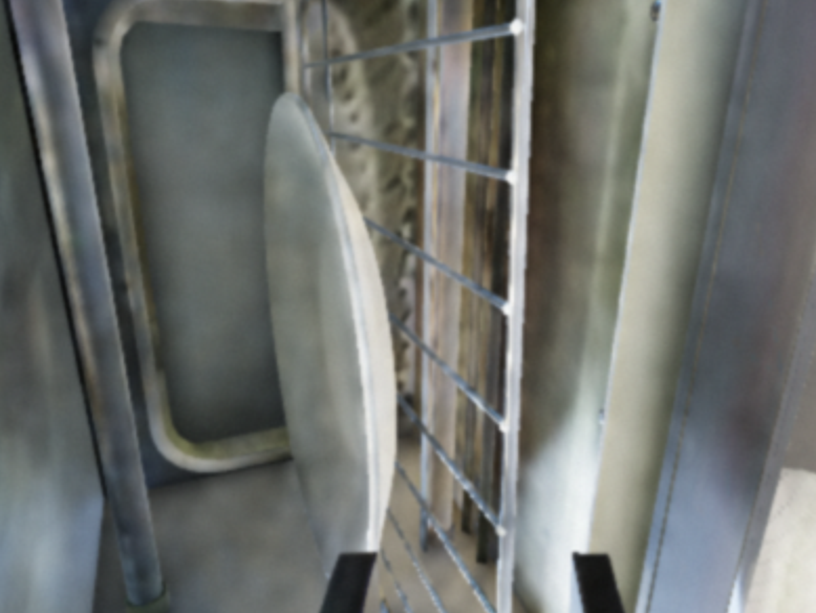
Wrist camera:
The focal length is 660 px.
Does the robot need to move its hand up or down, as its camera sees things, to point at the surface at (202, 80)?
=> up
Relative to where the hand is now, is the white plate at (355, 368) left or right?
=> left
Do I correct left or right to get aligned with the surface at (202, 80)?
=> left
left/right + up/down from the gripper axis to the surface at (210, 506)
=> 0.132 m to the left, then 0.099 m down
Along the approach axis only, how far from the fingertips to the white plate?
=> 0.105 m
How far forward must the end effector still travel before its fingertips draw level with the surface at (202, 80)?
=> 0.195 m
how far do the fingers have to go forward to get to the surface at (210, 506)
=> 0.171 m
